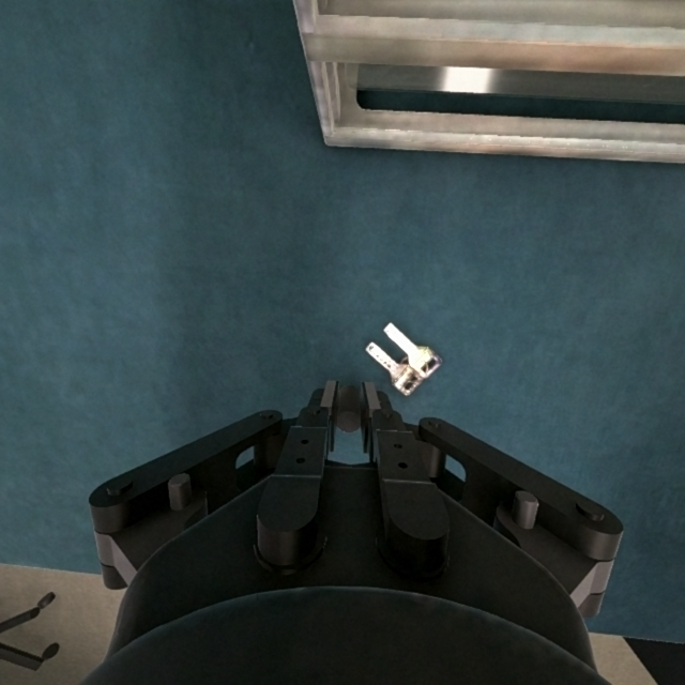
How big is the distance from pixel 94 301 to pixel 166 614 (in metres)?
0.199

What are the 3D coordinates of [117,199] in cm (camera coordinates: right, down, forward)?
(-13.2, -8.4, 16.0)

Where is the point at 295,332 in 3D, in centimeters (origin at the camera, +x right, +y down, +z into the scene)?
(-3.0, -0.7, 17.7)

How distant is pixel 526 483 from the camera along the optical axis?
7.6 centimetres

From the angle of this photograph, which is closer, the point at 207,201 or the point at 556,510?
the point at 556,510

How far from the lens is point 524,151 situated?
0.466ft

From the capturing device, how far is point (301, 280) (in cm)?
16.8

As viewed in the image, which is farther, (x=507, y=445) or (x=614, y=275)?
(x=507, y=445)

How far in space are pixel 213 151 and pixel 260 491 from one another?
6.84 inches

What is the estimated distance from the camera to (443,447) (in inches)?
3.77

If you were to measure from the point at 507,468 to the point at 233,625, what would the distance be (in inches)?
3.31

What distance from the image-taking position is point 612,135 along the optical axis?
138 millimetres

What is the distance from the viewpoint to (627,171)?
14.8 centimetres

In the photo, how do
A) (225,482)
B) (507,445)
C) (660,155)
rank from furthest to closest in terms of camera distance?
(507,445) → (660,155) → (225,482)

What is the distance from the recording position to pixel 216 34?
0.139 metres

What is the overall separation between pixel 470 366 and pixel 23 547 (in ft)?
1.293

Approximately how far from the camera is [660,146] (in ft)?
0.442
